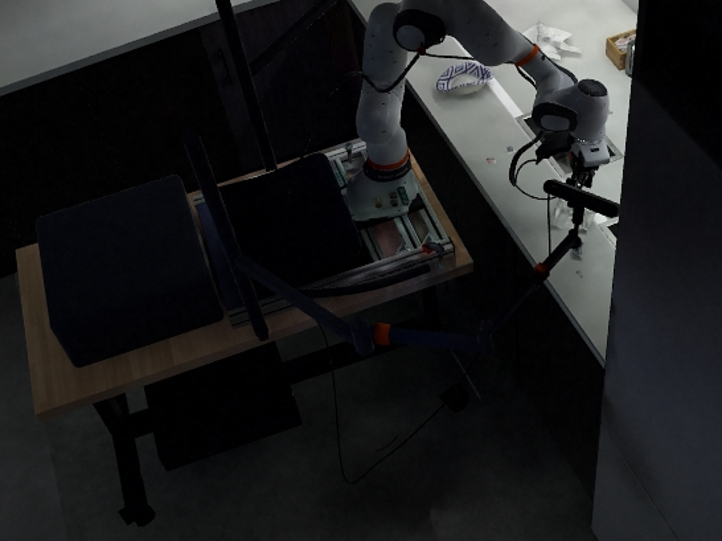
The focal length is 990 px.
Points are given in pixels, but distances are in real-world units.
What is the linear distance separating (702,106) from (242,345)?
1.454 m

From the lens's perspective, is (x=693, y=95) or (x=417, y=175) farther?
(x=417, y=175)

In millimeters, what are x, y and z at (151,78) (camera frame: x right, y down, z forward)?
(-748, -684, 3529)

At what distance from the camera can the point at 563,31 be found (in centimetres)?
308.2

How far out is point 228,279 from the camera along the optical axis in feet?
8.929

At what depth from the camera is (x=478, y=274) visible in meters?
3.172

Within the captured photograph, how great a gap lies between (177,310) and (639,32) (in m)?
1.438

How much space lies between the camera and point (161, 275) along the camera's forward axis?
8.347 feet

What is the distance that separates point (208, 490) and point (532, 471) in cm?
104.2

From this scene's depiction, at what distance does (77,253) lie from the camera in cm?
263.2

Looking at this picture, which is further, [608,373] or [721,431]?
[608,373]

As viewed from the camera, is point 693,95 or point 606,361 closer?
point 693,95

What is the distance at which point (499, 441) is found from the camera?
125.77 inches

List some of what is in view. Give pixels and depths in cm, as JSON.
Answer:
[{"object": "patterned dish", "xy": [467, 77], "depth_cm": 302.1}]

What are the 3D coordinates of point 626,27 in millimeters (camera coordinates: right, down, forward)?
(824, -756, 3075)

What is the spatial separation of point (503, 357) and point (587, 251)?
801 millimetres

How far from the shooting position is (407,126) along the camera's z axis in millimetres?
3333

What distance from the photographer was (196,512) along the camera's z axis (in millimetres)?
3182
